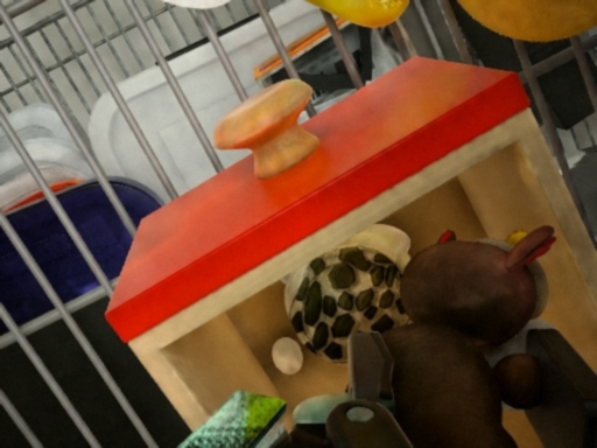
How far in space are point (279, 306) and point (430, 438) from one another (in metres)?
0.127

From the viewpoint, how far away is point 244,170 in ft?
0.758

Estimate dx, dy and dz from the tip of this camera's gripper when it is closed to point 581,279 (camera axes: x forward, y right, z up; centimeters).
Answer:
(1.7, 3.8, 2.0)

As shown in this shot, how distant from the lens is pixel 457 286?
0.536 feet

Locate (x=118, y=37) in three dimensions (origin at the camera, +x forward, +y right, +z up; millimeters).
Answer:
(935, -241, 249)

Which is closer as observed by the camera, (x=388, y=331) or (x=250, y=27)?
(x=388, y=331)

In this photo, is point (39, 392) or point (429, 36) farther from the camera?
point (429, 36)

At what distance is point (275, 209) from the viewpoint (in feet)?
0.561

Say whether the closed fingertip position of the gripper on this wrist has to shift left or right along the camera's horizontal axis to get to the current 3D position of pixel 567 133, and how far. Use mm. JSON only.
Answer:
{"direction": "right", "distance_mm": 364}

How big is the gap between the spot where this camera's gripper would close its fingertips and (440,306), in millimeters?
15

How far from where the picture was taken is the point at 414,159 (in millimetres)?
168

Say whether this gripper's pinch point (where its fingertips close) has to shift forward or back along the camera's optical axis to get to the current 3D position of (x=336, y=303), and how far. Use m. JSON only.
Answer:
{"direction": "forward", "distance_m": 0.074}

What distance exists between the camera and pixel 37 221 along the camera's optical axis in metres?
0.612

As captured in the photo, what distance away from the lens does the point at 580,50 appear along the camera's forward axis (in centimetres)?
26.2

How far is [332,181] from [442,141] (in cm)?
2.8

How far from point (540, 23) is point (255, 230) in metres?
0.111

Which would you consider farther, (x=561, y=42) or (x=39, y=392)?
(x=561, y=42)

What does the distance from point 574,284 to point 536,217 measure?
0.84 inches

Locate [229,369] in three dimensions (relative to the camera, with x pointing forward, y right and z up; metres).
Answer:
(0.226, -0.022, -0.047)

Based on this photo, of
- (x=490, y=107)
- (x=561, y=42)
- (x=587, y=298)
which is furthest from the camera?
(x=561, y=42)

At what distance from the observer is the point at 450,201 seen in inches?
10.42

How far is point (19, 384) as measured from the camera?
0.652 metres

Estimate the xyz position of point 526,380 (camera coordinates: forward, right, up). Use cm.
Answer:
(15.2, 5.0, -3.4)

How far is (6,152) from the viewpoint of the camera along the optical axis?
64.5 cm

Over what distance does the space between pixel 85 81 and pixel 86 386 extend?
1.504 feet

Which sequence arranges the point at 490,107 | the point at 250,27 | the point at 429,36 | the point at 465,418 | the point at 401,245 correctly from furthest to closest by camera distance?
the point at 429,36 → the point at 250,27 → the point at 401,245 → the point at 490,107 → the point at 465,418
